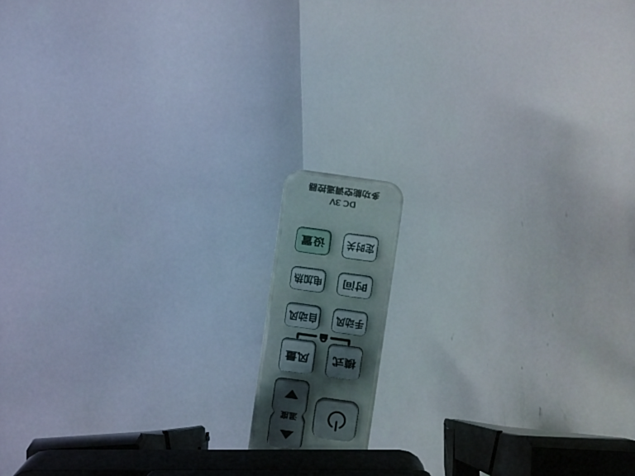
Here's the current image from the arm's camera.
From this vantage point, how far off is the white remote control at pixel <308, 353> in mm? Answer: 210 mm
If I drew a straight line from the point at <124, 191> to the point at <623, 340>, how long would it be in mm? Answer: 490 mm
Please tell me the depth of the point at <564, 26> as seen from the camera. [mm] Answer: 288 mm
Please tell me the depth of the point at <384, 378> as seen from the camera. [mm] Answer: 539 mm
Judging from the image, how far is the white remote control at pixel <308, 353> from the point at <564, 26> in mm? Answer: 173 mm
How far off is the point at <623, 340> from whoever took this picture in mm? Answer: 280 mm
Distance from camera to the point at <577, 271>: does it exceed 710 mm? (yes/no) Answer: no
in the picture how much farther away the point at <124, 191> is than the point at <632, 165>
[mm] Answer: 400 mm
